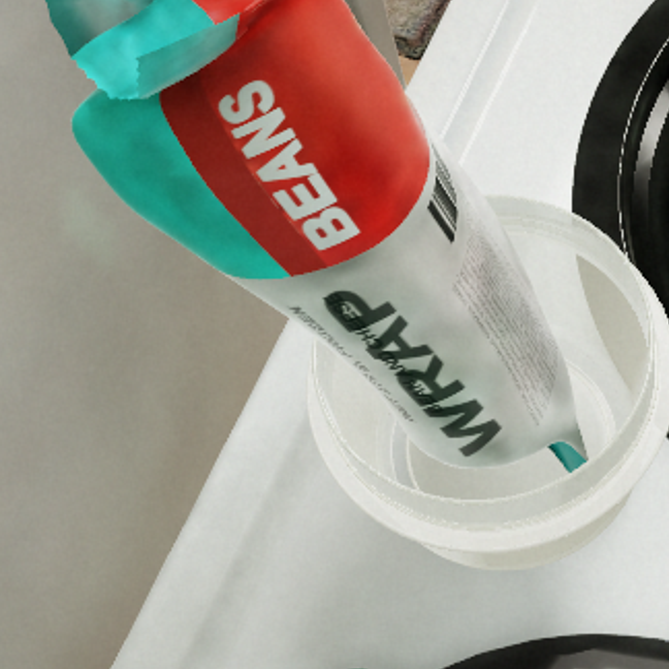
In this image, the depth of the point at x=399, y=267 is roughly 28.7 cm.
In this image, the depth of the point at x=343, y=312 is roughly 29.3 cm.
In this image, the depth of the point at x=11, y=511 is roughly 75.1 cm.
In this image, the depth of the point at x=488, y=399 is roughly 31.7 cm.
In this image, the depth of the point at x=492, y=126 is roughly 45.1 cm.
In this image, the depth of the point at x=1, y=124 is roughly 64.2 cm.
